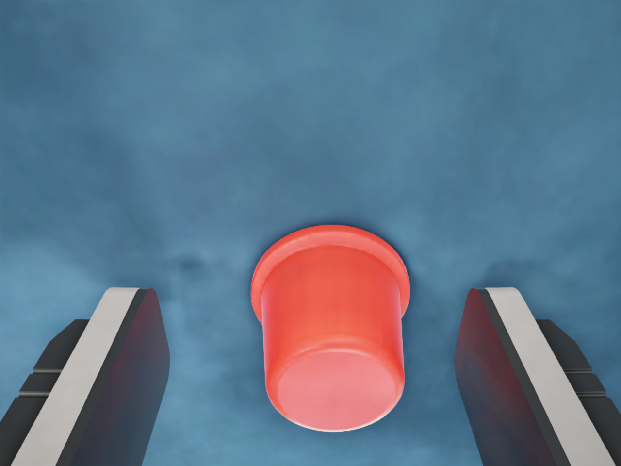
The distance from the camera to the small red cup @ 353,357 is 8 cm.
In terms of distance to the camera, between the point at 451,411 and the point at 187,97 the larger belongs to the point at 451,411.
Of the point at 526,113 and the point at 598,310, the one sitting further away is the point at 598,310.
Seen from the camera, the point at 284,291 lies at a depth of 9 cm.
